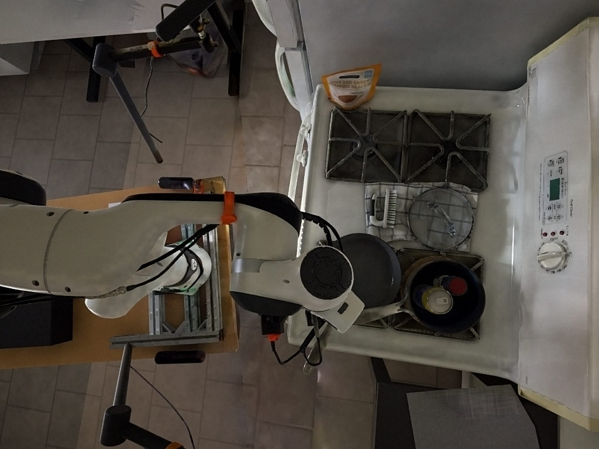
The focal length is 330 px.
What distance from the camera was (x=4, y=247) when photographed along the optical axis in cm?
36.1

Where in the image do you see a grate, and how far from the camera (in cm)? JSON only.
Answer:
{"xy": [335, 108], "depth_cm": 93.7}

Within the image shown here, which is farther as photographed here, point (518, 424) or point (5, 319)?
point (5, 319)

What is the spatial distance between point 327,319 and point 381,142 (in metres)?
0.558

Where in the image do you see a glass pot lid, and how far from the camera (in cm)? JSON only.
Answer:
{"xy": [452, 220], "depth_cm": 85.7}

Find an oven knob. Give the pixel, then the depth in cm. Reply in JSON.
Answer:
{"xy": [556, 259], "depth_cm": 63.1}

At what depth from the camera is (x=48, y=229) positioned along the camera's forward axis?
37.7 cm

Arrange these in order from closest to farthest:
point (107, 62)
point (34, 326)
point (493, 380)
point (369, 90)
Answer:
point (107, 62), point (369, 90), point (34, 326), point (493, 380)

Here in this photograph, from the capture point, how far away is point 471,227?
0.855 meters

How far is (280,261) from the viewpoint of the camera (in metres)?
0.451

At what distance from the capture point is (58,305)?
1125 millimetres

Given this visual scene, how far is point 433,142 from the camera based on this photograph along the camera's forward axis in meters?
0.936

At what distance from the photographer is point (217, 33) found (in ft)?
6.279

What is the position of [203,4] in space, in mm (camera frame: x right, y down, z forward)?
(-188, -429, 640)

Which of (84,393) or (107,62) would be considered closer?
(107,62)

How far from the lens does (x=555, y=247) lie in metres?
0.638

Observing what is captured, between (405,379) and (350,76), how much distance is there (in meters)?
1.515

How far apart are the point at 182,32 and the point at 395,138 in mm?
1417

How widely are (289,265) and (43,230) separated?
28.9 centimetres

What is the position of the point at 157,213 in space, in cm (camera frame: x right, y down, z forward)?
(-18.9, -1.5, 43.4)

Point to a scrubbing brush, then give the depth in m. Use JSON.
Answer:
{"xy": [392, 200], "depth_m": 0.871}
